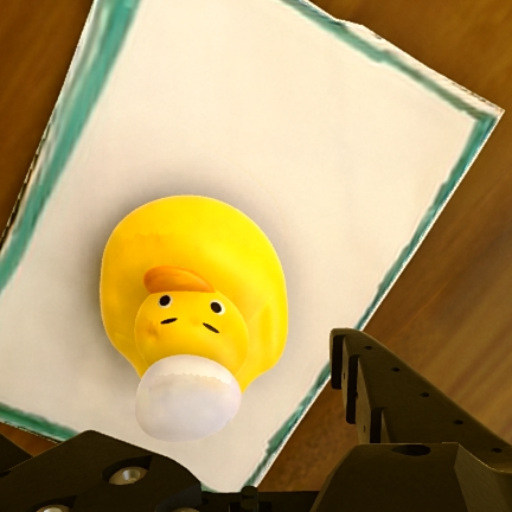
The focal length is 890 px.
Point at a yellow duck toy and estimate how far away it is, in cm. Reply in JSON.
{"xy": [196, 327], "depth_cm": 20.2}
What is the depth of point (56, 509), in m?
0.095
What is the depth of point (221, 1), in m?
0.220
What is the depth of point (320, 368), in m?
0.268
